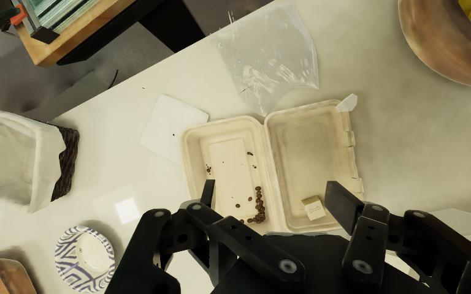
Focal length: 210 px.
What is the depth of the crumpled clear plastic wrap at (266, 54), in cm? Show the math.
Actual size ≈ 16.1 cm
Endpoints: (228, 74), (309, 33)
Apparent size = √((309 - 228)² + (74 - 33)²) = 91 px
Distance from the camera = focal length × actual size / apparent size = 210 × 16.1 / 91 = 37.2 cm
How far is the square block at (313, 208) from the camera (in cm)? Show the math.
Actual size ≈ 3.9 cm
Endpoints: (309, 197), (317, 217)
Apparent size = √((317 - 309)² + (217 - 197)²) = 22 px
Distance from the camera = focal length × actual size / apparent size = 210 × 3.9 / 22 = 37.2 cm
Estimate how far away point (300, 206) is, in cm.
39.8
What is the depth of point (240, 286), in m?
0.069
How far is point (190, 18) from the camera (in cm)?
62.9
